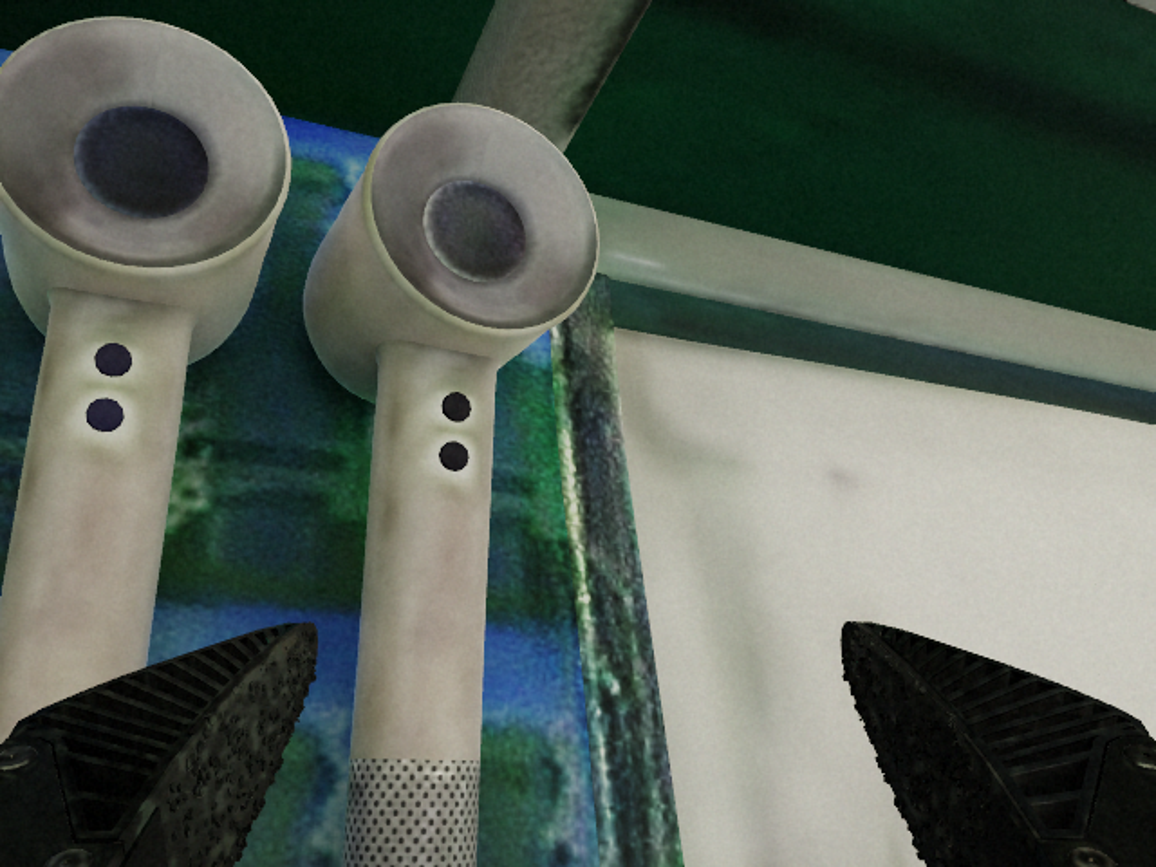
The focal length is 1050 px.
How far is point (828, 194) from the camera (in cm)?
60.6
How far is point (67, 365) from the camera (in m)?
0.286
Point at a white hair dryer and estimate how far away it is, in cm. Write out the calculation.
Pixel: (414, 293)
Opposite edges: (346, 792), (485, 106)
Span in pixels = sqrt((485 - 346)^2 + (792 - 106)^2) = 700 px
Physical span ≈ 21.4 cm
Distance from the camera = focal length * physical span / span in pixels = 1050 * 21.4 / 700 = 32.1 cm
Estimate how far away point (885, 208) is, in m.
0.623
